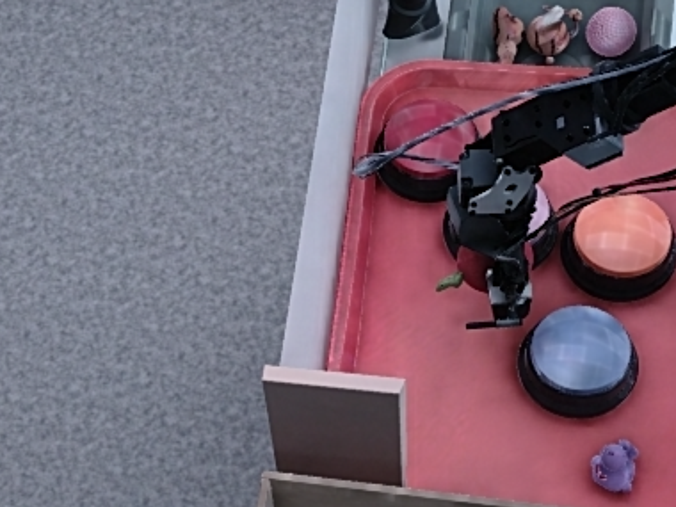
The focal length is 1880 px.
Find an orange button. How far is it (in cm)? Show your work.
Location: (595, 258)
Edges: (564, 267), (673, 231)
Span in the image = √((673 - 564)² + (267 - 231)²) = 115 px
True span ≈ 8.6 cm
Depth = focal length × true span / span in the image = 1880 × 8.6 / 115 = 140.6 cm
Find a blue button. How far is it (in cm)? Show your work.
Location: (586, 363)
Edges: (518, 362), (638, 362)
Span in the image = 638 - 518 = 120 px
True span ≈ 8.9 cm
Depth = focal length × true span / span in the image = 1880 × 8.9 / 120 = 139.4 cm
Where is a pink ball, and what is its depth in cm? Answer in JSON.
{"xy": [611, 36], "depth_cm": 160.6}
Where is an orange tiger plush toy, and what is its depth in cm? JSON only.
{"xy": [543, 38], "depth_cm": 161.9}
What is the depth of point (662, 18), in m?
1.569
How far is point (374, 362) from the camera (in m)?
1.460
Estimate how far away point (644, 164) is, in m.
1.505
